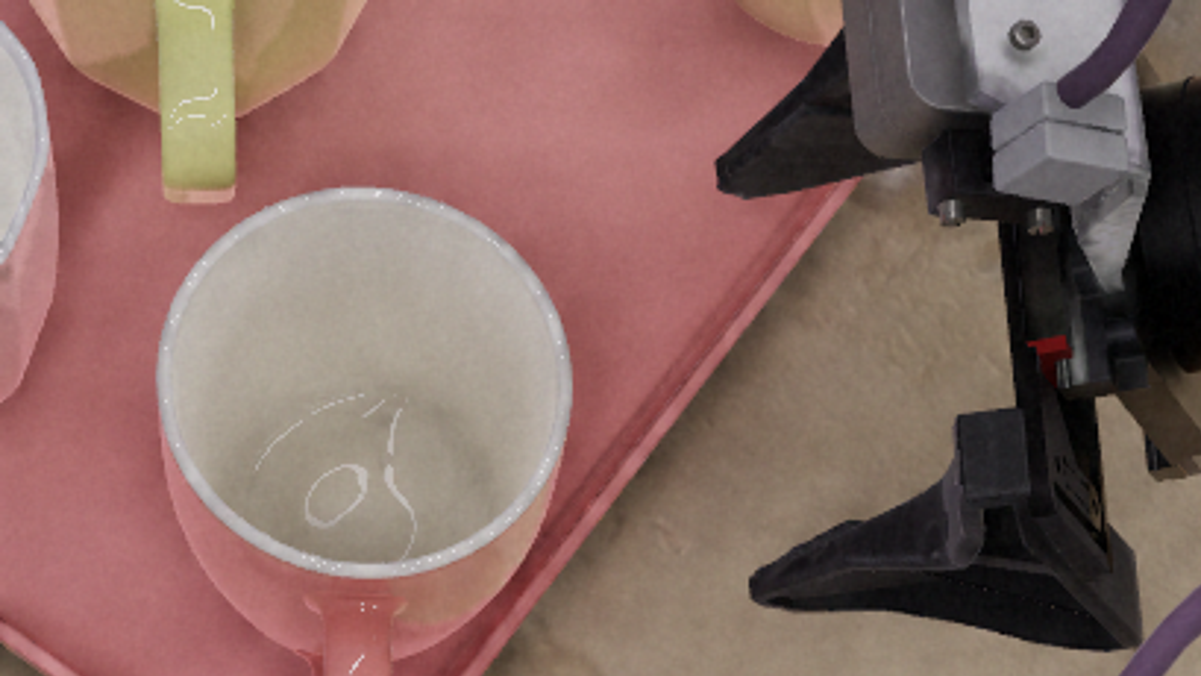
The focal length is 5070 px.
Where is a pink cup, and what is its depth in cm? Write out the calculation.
Pixel: (298, 448)
Edges: (237, 610), (475, 219)
Span in pixels = √((475 − 237)² + (610 − 219)²) = 458 px
Actual span ≈ 9.5 cm
Depth = focal length × actual span ÷ span in pixels = 5070 × 9.5 ÷ 458 = 105.2 cm
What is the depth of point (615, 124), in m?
1.143
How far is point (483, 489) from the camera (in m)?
1.099
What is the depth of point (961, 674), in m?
1.121
